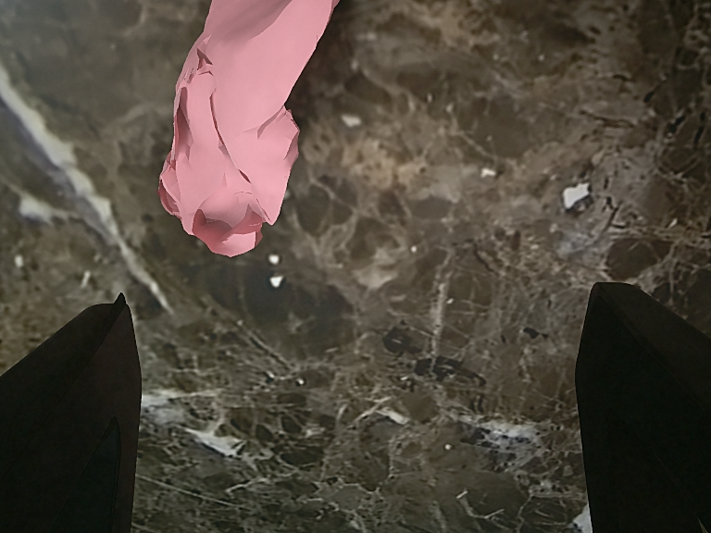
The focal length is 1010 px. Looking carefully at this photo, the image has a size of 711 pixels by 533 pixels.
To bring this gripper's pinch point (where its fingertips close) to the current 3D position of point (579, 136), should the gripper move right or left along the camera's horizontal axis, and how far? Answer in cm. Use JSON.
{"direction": "right", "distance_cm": 5.4}

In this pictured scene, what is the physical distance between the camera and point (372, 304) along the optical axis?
273mm

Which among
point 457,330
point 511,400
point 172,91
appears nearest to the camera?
point 172,91

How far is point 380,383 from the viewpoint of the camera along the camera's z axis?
297 millimetres

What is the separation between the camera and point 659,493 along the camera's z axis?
109 millimetres

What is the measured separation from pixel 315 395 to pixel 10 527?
0.225m

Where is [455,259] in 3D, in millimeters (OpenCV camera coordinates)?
(26, -2, 264)

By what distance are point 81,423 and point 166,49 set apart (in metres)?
0.134

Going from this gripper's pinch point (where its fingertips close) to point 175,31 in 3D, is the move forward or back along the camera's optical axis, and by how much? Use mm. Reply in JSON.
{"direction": "forward", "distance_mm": 89}

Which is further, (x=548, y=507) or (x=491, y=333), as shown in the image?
(x=548, y=507)

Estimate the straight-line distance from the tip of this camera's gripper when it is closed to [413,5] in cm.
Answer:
11.1

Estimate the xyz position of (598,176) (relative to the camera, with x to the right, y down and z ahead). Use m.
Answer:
(0.059, -0.022, 0.248)

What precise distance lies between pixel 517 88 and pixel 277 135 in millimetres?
65

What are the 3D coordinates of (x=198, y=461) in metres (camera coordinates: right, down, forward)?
(-0.050, 0.062, 0.317)

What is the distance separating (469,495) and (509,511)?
0.019 meters

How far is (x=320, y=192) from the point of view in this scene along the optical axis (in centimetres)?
24.4

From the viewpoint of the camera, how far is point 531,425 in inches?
12.51

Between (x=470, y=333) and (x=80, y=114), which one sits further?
(x=470, y=333)

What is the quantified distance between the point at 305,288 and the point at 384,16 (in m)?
0.082

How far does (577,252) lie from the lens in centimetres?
26.6

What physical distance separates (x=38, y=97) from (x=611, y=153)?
13.3 cm

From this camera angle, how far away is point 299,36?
0.580 ft

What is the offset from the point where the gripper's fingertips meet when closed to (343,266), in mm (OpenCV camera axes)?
(-2, -10, 141)

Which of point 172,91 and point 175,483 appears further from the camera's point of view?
point 175,483

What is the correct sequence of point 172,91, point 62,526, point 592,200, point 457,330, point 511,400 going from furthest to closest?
point 511,400 > point 457,330 > point 592,200 > point 172,91 > point 62,526

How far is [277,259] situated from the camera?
258 mm

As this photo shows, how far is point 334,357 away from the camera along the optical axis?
0.287m
